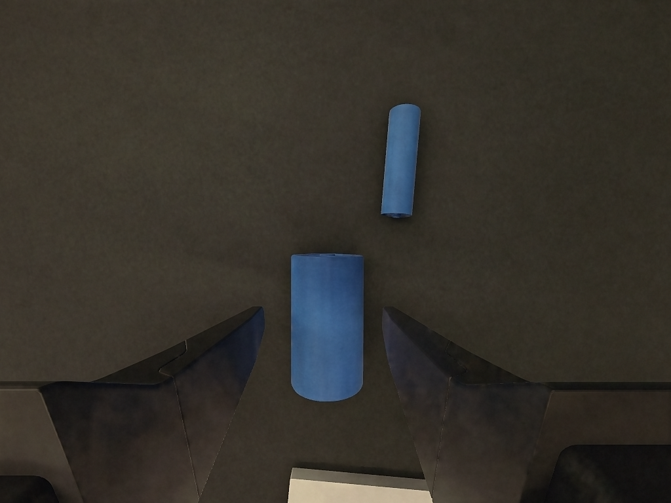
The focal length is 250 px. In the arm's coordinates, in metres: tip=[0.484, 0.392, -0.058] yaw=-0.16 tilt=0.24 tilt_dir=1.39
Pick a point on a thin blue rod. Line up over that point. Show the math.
Thin blue rod: at (402, 165)
Where the gripper would land: (325, 304)
Error right in the image: about 0.036 m
Error up in the image: about 0.068 m
Image right, in the arm's axes = (cos(yaw), sin(yaw)) = (cos(-0.16), sin(-0.16)) = (0.987, -0.159)
Image up, in the arm's axes = (-sin(yaw), cos(yaw)) = (0.159, 0.987)
Move = error right * image right + error up * image up = 0.036 * (0.987, -0.159) + 0.068 * (0.159, 0.987) = (0.046, 0.061) m
Target = tip + move = (0.484, 0.392) + (0.046, 0.061) = (0.530, 0.453) m
Distance to move = sqrt(0.046^2 + 0.061^2) = 0.076 m
Lined up to begin with (within 0.02 m)? 0.076 >= 0.02, so no
